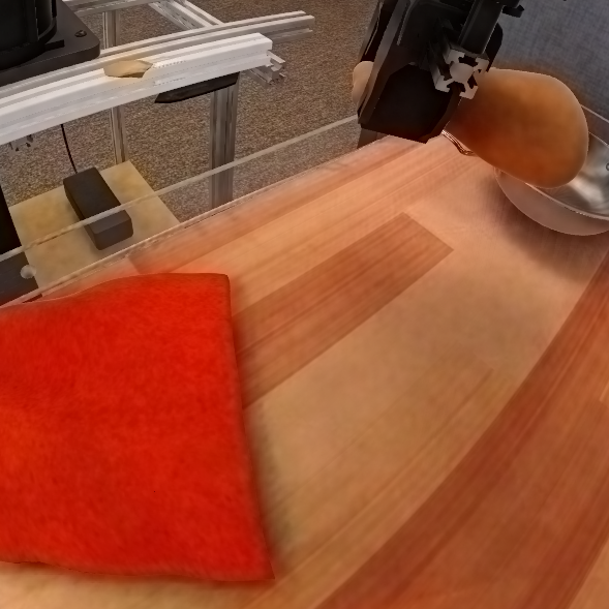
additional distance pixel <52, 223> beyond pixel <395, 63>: 20.9 inches
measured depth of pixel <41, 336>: 5.4 inches
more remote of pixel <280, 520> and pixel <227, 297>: pixel <227, 297>
